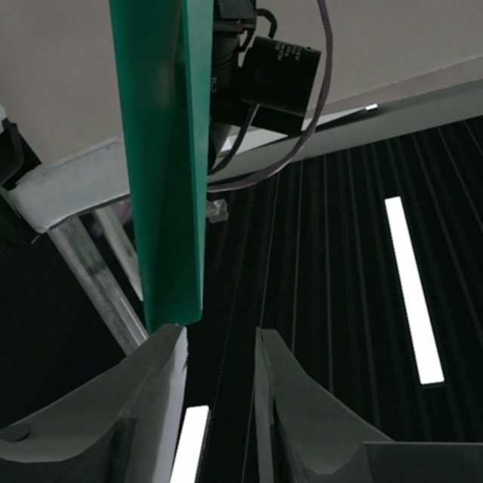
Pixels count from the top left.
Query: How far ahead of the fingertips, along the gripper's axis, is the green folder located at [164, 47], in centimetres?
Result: Still 9.2 centimetres.
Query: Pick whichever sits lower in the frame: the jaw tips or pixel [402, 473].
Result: Pixel [402, 473] is lower in the frame.
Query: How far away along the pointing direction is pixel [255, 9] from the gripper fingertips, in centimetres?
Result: Pixel [255, 9]: 29.6 centimetres.
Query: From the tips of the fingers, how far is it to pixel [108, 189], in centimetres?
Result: About 43.5 centimetres from pixel [108, 189].
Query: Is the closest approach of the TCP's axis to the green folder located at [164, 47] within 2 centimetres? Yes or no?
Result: No.
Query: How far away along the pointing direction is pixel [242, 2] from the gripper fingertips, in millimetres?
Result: Around 264 millimetres to go.
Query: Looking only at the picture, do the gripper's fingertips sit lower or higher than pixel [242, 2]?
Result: In the picture, the gripper's fingertips appear lower than pixel [242, 2].
